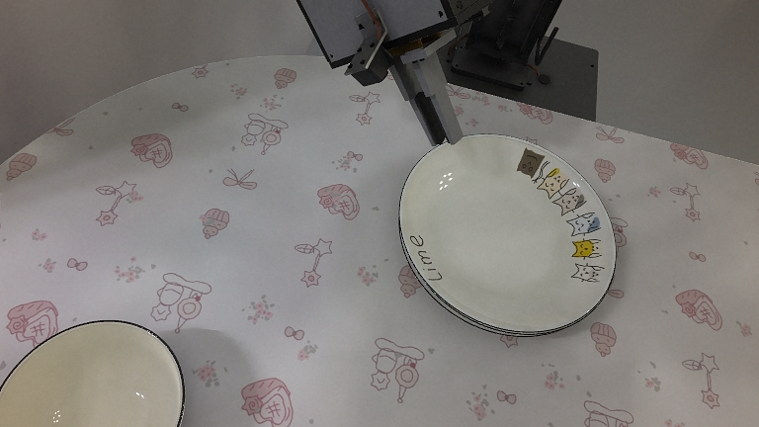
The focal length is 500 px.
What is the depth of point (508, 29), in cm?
102.6
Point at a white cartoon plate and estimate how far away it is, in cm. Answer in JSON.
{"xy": [491, 243], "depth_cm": 46.9}
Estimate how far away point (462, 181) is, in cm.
49.6
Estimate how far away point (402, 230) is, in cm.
43.3
